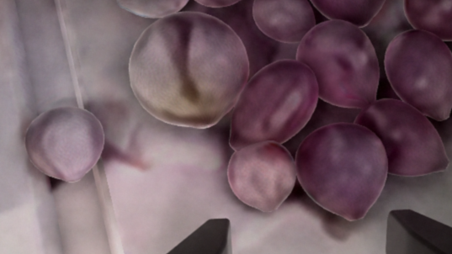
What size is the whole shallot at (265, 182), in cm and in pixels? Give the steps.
Real size ≈ 2.0 cm
Edge pixels: (251, 144), (275, 209)
Apparent size = sqrt((275 - 251)^2 + (209 - 144)^2) = 69 px
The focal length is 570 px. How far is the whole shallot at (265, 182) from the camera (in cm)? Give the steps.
Distance from the camera = focal length * real size / apparent size = 570 * 2.0 / 69 = 16.5 cm
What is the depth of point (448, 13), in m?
0.175
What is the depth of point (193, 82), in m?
0.154
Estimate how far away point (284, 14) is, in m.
0.176
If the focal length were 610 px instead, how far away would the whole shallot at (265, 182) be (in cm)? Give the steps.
Distance from the camera = focal length * real size / apparent size = 610 * 2.0 / 69 = 17.7 cm
